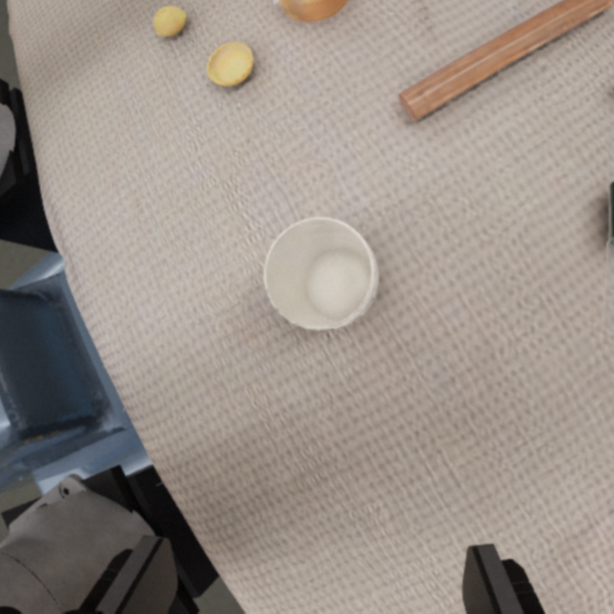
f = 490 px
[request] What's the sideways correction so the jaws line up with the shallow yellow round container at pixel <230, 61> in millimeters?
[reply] 109 millimetres to the left
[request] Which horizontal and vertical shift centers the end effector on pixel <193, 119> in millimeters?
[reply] 145 millimetres to the left, 199 millimetres up
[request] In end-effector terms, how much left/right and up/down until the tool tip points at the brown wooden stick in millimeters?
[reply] 132 millimetres to the right, 244 millimetres up
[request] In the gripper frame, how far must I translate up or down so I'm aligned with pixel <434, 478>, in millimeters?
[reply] 112 millimetres down
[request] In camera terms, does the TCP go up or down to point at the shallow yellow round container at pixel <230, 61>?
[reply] up
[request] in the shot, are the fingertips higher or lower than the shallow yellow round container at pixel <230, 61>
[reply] lower
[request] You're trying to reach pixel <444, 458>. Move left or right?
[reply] right
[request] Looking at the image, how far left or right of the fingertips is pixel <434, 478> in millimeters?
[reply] 79 millimetres to the right
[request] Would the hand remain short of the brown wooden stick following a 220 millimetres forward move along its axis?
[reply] yes
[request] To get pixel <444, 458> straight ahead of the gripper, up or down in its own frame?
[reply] down
